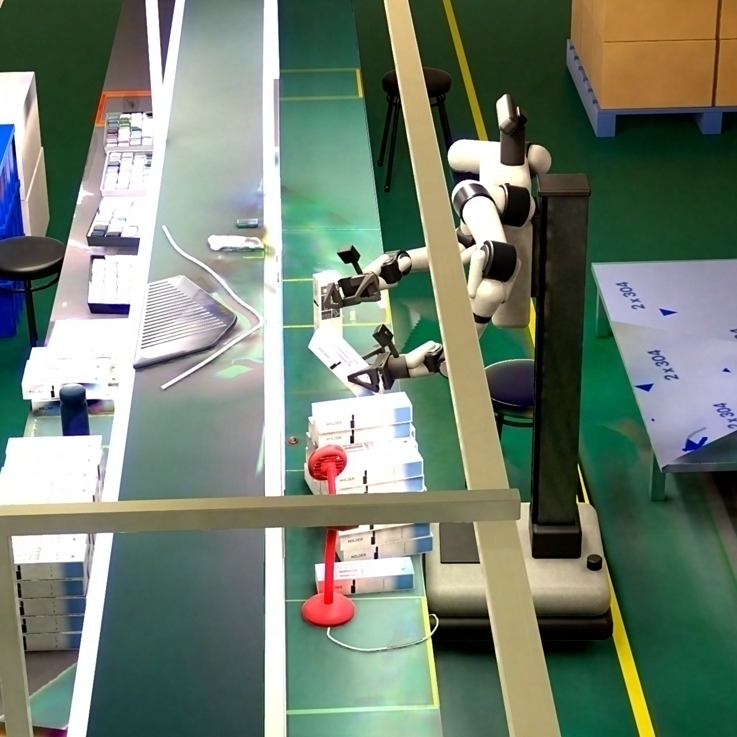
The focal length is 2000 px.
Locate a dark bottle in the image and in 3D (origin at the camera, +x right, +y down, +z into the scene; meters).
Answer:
(76,397), at (-0.678, 0.066, 4.657)

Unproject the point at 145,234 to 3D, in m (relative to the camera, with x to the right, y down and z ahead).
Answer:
(-0.563, -0.338, 5.056)

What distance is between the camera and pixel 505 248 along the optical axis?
4.466 metres

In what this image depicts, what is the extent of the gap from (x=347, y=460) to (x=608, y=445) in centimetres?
205.6

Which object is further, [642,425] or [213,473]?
[642,425]

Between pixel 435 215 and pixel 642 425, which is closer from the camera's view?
pixel 435 215

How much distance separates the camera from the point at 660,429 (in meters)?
5.844

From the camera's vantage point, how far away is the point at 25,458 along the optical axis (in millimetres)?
4344

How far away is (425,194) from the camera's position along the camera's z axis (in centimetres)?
342.7

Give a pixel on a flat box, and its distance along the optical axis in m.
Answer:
(35, 381), 4.934 m

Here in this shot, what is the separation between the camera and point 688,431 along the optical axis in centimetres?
583.0

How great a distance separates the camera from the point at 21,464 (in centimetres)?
431.7

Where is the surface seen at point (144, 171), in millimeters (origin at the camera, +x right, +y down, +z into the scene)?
(-706, -622, 6322)

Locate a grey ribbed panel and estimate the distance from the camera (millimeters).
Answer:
[197,323], 4561 millimeters

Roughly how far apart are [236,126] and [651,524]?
1.656 meters

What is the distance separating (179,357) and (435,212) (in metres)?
1.224

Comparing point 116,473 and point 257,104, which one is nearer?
point 116,473

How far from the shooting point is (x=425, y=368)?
4.671m

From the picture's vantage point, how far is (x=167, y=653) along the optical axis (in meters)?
3.434

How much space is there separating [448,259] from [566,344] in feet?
6.096
